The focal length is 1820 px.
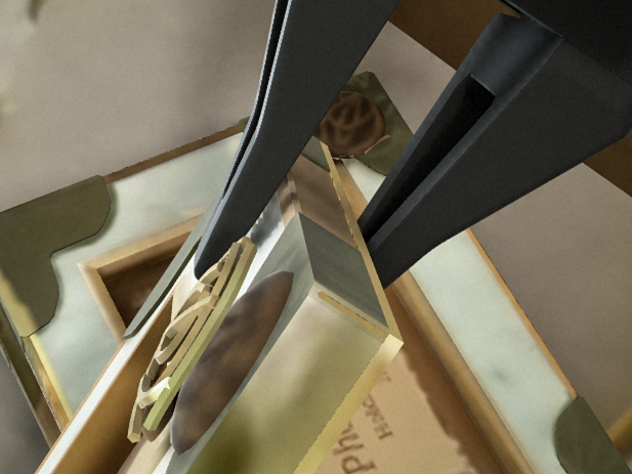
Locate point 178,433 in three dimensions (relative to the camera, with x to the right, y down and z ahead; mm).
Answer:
(-21, 30, 274)

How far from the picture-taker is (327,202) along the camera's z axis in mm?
346

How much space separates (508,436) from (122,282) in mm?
163

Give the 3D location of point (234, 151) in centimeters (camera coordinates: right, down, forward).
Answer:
(-3.3, -3.5, 73.1)

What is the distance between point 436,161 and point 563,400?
0.333 metres

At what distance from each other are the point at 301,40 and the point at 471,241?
40.6 cm

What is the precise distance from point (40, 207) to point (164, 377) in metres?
0.454

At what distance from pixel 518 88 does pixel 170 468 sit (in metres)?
0.090

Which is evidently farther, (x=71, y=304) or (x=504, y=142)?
(x=71, y=304)

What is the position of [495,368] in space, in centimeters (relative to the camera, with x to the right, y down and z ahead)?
(6.7, 4.9, 67.9)

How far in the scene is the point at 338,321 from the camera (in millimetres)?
259

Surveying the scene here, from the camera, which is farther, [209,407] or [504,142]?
[504,142]

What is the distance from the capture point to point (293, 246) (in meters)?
0.293

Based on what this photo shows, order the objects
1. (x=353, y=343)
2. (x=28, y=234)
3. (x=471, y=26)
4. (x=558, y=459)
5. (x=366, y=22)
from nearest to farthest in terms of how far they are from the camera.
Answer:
1. (x=353, y=343)
2. (x=366, y=22)
3. (x=558, y=459)
4. (x=28, y=234)
5. (x=471, y=26)

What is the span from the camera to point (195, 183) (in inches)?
28.41

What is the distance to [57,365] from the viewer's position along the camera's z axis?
0.676 meters

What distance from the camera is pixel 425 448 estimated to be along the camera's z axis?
67.3 centimetres

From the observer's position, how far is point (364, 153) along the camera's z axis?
2.393 feet

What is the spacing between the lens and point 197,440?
26.9 cm

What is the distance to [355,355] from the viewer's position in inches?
10.22

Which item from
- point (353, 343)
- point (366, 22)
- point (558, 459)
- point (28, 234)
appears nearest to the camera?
point (353, 343)

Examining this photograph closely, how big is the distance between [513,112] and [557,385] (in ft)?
1.238

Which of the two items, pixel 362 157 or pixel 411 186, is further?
pixel 362 157
